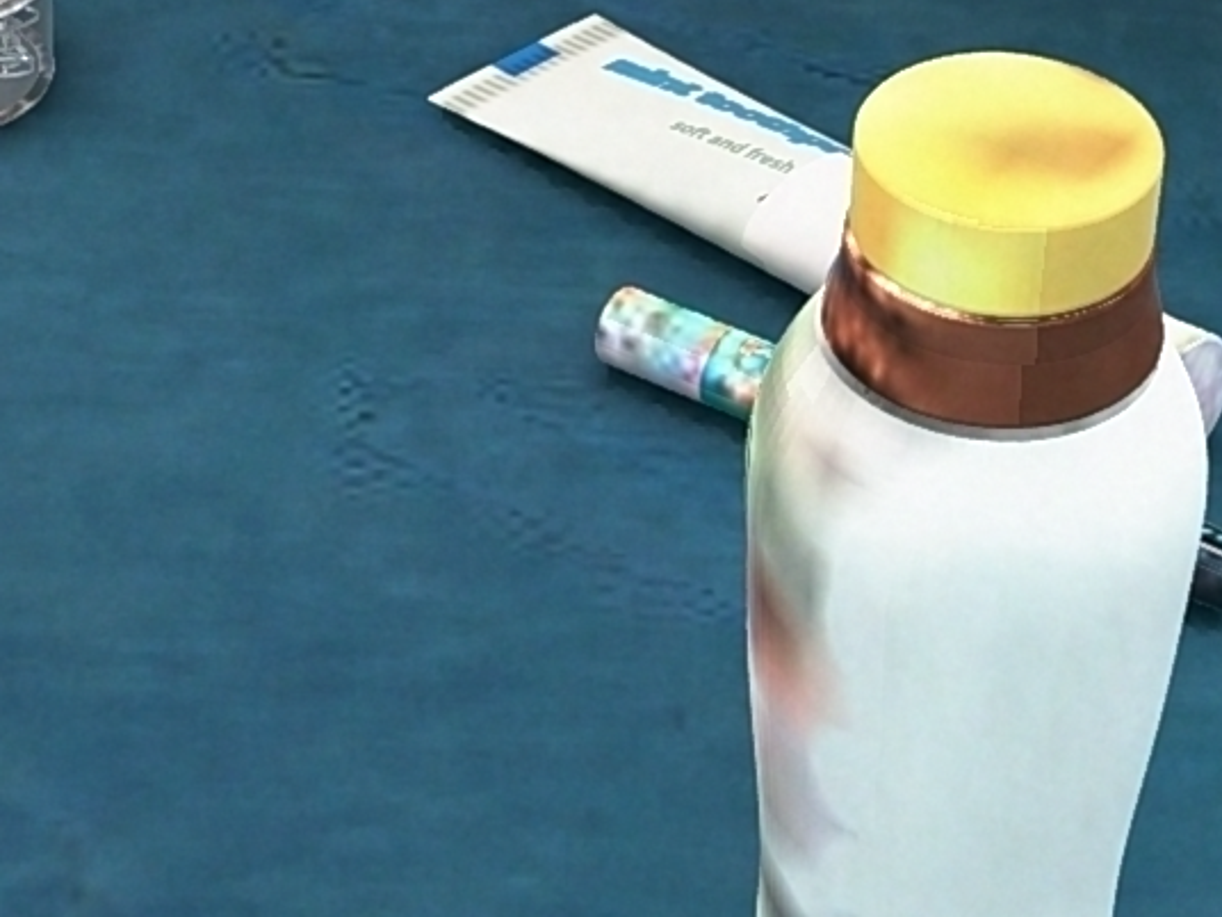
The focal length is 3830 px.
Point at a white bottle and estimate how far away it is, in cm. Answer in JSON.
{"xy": [981, 610], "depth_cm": 50.7}
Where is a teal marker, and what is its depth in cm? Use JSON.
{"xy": [691, 341], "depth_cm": 78.1}
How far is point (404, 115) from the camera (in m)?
0.87
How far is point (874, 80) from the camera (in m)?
0.89
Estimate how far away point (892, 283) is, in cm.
50.0
